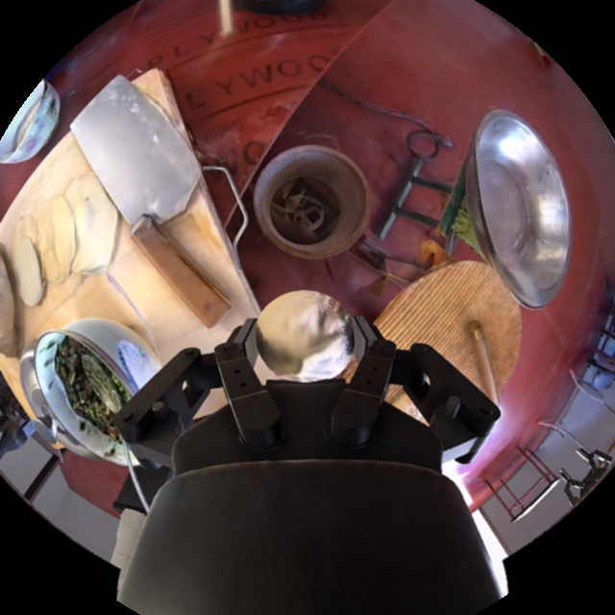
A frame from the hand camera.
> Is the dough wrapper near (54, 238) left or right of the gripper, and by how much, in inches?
Roughly 11.5 in to the left for the dough wrapper near (54, 238).
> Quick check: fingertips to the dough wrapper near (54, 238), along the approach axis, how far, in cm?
The dough wrapper near (54, 238): 3.9 cm.
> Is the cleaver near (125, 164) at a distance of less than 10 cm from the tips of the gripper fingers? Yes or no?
no
